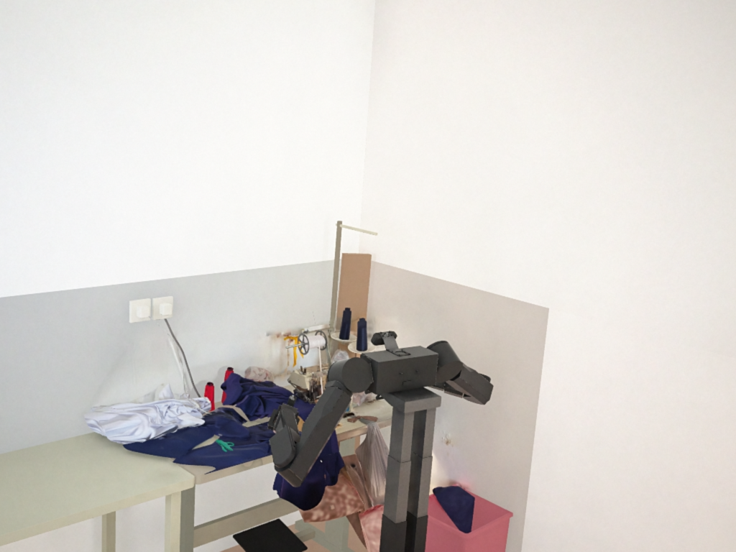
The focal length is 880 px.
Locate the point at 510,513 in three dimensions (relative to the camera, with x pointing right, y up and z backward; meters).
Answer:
(0.589, -0.981, -3.626)

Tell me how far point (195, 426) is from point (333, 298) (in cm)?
91.7

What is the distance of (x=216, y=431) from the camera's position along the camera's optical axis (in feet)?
11.008

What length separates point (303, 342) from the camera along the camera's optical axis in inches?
136.90

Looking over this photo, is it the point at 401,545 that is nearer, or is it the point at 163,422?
the point at 401,545

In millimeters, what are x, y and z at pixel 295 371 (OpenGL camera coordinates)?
(-293, -389, -3564)

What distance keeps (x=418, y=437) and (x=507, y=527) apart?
0.859 metres

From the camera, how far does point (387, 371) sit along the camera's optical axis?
2.999 m

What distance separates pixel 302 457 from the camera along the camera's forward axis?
9.125 ft

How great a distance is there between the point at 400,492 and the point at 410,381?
1.258 feet

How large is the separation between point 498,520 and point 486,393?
541 millimetres

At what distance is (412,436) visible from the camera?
118.35 inches

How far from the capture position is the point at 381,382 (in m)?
2.992

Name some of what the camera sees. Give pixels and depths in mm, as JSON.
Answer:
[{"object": "navy fabric", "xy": [177, 447], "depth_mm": 3196}, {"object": "thread stand", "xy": [333, 336], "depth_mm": 3940}, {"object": "overlock machine", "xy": [312, 377], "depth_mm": 3460}]

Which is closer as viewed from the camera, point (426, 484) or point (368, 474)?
point (426, 484)

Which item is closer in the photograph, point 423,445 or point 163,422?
point 423,445

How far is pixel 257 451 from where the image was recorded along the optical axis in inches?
126.93

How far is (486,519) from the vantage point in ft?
12.260
